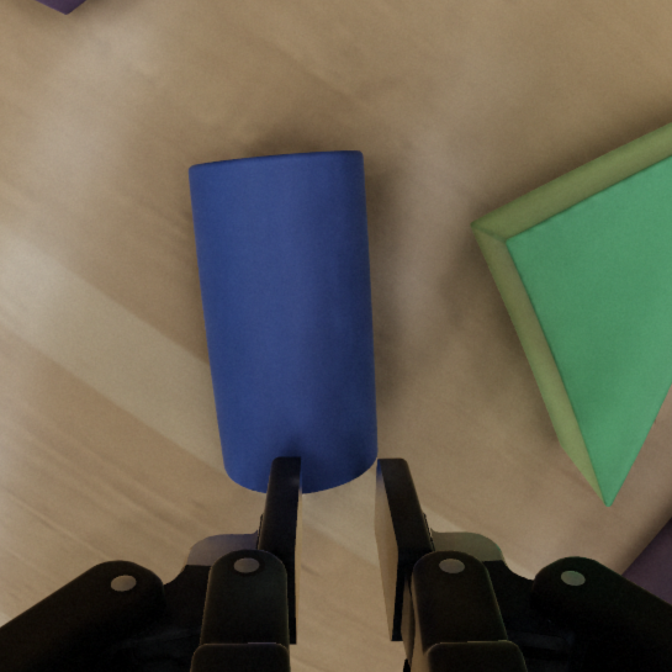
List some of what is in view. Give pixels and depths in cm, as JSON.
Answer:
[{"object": "green triangle", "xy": [609, 271], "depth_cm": 12.9}, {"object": "blue cylinder", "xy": [279, 264], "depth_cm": 12.6}]

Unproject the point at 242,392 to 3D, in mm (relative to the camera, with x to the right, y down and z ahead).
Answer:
(-20, 12, 136)

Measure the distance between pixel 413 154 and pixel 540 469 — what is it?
3.92 inches

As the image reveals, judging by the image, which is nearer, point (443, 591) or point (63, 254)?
point (443, 591)

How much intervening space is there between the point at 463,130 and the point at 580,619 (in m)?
0.12

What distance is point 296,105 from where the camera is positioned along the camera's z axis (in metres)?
0.15

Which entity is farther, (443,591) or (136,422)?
(136,422)

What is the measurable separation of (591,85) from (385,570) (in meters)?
0.13

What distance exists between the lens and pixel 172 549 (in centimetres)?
19.0

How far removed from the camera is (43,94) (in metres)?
0.15

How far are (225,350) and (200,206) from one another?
3.1 centimetres

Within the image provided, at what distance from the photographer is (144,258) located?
0.540 feet

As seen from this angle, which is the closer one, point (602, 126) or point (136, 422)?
point (602, 126)

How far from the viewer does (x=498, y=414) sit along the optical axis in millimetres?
178

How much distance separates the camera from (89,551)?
190mm

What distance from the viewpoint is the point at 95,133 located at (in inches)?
6.10

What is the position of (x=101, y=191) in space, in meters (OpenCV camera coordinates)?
(-0.062, -0.039, 0.159)

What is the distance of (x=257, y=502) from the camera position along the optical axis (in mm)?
185
